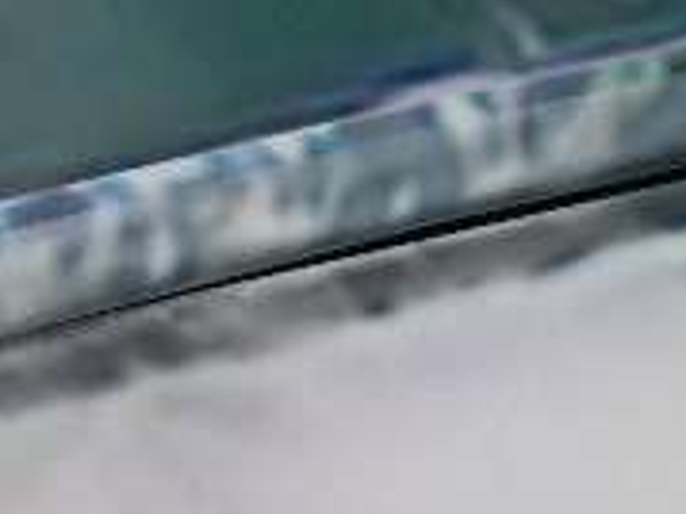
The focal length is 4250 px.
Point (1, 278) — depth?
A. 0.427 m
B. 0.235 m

A

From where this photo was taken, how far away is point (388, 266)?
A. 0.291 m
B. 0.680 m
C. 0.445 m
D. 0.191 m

C

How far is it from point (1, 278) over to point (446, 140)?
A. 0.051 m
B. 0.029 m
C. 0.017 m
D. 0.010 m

A

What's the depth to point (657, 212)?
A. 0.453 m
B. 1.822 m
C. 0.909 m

A

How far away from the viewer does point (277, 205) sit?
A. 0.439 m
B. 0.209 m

A

